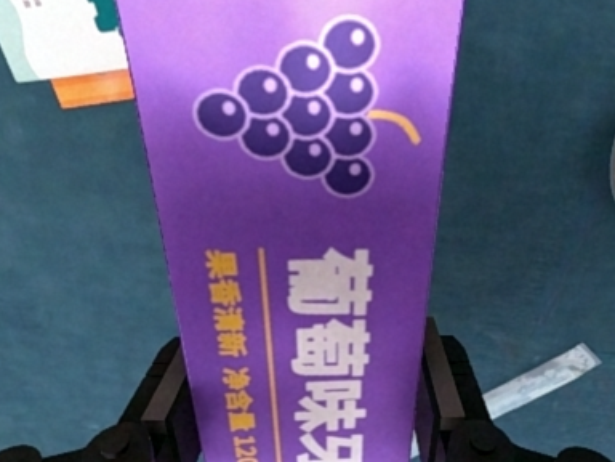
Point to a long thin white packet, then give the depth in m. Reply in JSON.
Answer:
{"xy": [503, 395], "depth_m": 0.313}

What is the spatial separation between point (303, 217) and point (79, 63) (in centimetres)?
11.0

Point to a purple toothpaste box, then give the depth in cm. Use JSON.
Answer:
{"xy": [324, 397], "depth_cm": 10.7}

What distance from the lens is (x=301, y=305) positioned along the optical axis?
0.314 feet

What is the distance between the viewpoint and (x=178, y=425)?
3.92 inches

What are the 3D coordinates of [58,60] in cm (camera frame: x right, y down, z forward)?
(-7.9, -5.5, 15.1)

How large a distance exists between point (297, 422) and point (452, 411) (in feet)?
0.12

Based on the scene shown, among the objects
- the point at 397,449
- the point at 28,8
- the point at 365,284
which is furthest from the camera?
the point at 28,8

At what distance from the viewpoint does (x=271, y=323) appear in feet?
0.32

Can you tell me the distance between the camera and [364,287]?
0.307 ft

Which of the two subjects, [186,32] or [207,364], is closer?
[186,32]

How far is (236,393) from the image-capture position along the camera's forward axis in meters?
0.11

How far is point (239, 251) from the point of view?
9.0 cm

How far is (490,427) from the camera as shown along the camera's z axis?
0.09 metres

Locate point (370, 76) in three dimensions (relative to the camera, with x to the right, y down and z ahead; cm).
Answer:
(1.1, -2.6, 7.5)

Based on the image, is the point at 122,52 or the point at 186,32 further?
the point at 122,52

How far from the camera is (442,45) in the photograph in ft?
0.24

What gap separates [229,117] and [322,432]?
7.9 cm

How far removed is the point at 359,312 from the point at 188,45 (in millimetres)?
60
